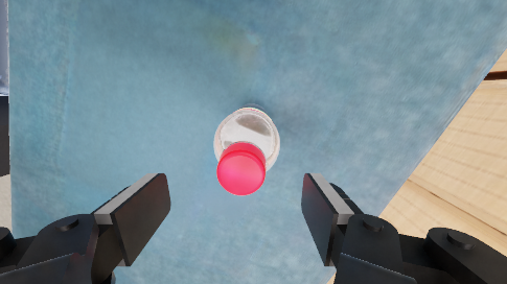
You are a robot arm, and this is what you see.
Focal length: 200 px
gripper lateral delta to the soda bottle at (248, 122) - Right: 0.5 cm.
pixel (41, 87) horizontal side vs hand - Left.
required lateral move for pixel (273, 40) - Right.
approach-axis distance from fingertips to the soda bottle at (248, 122) - 7.1 cm.
